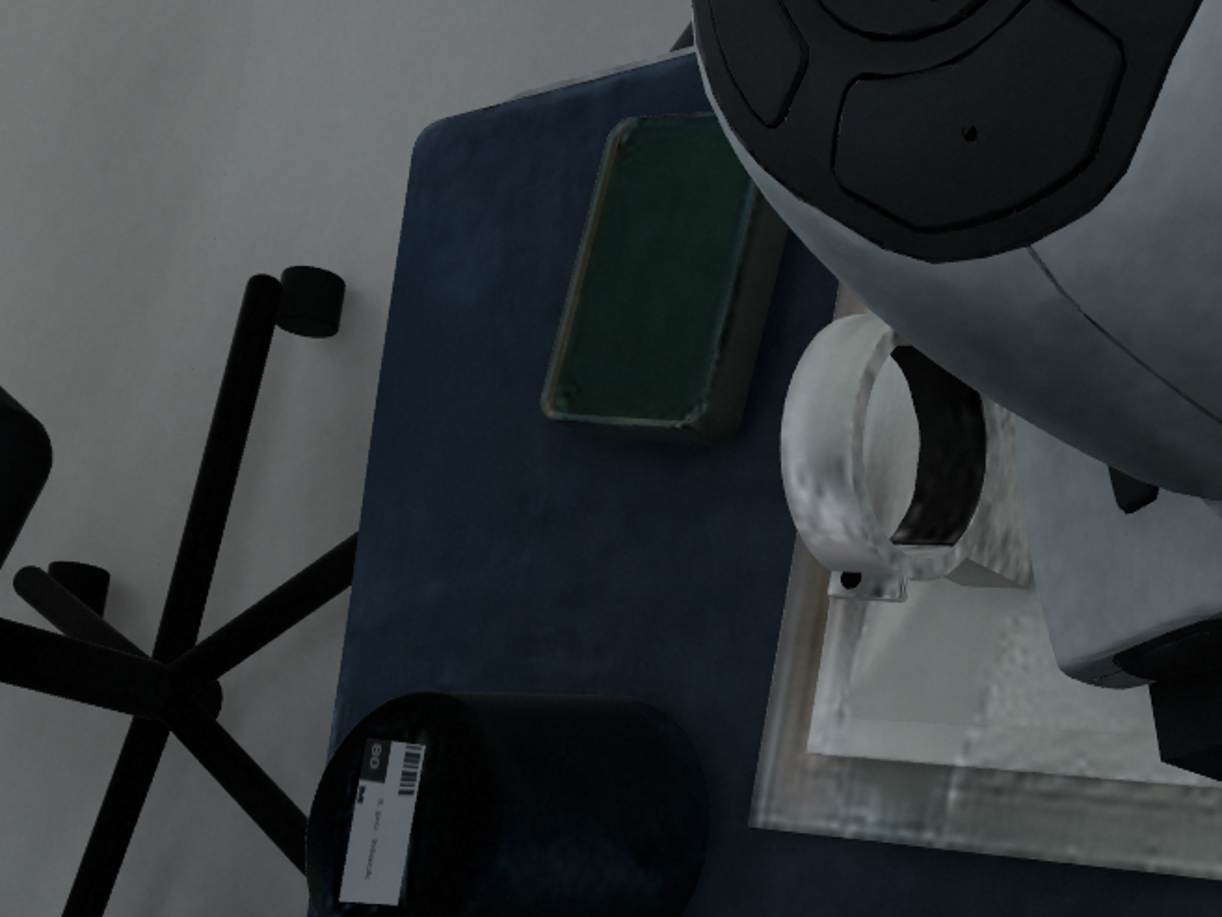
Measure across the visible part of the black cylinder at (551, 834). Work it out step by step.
True span ≈ 12.3 cm
Endpoints: (307, 830), (708, 838)
Span in the image = √((708 - 307)² + (838 - 830)²) = 401 px
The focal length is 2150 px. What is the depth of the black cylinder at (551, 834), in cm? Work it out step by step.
Distance from the camera = focal length × true span / span in the image = 2150 × 12.3 / 401 = 65.9 cm
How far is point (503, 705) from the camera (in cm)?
64.1
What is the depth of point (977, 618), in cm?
60.4
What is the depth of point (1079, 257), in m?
0.226
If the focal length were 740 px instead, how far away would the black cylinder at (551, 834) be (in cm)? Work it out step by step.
Distance from the camera = focal length × true span / span in the image = 740 × 12.3 / 401 = 22.7 cm
